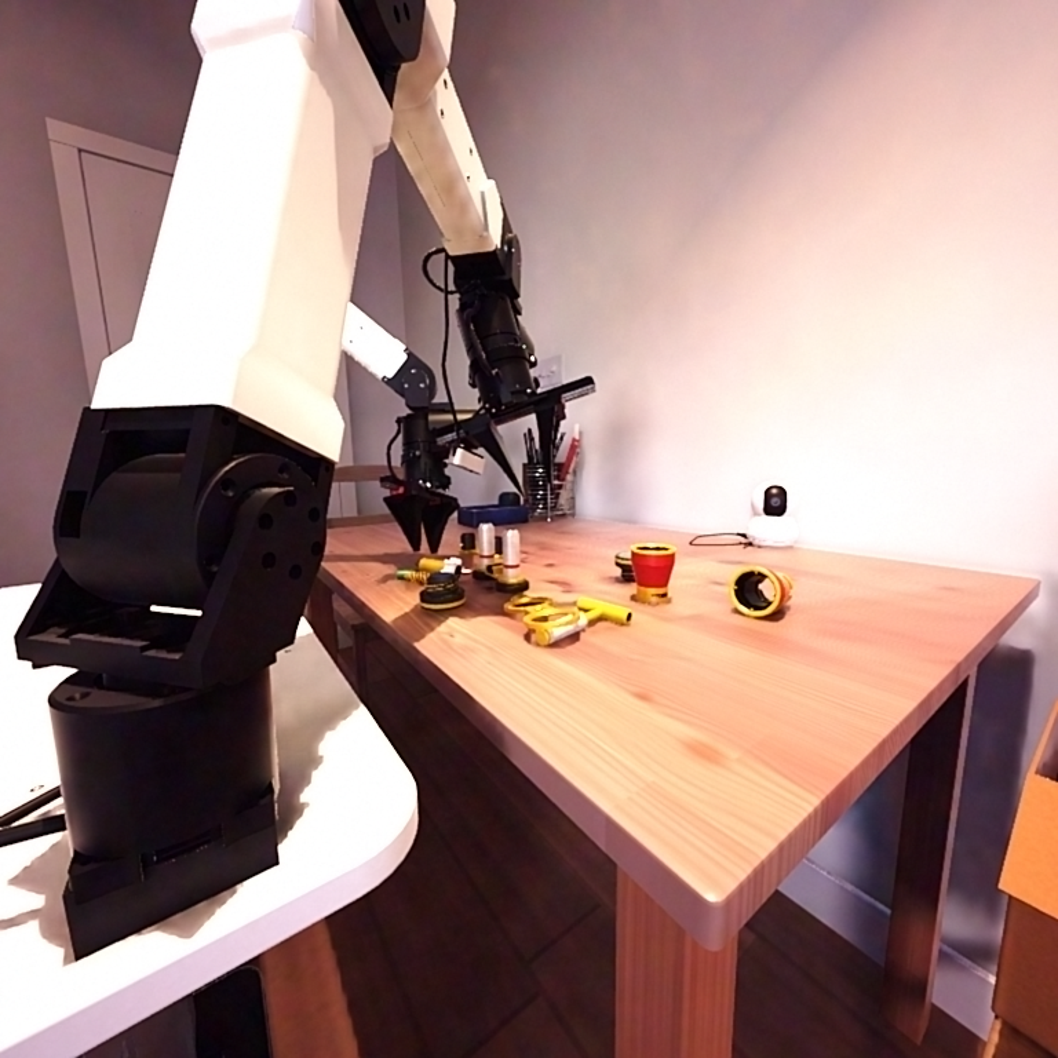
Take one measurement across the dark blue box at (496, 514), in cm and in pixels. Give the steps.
Actual span ≈ 19.1 cm
Edge pixels: (457, 518), (528, 512)
Apparent span = √((528 − 457)² + (518 − 512)²) = 71 px
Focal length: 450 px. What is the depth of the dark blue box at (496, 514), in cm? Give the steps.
Distance = focal length × actual span ÷ apparent span = 450 × 19.1 ÷ 71 = 121.1 cm
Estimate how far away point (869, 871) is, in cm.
81.3
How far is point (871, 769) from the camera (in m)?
0.254
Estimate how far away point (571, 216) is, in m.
1.249
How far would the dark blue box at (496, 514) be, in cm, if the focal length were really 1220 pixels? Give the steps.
Distance = focal length × actual span ÷ apparent span = 1220 × 19.1 ÷ 71 = 328.2 cm
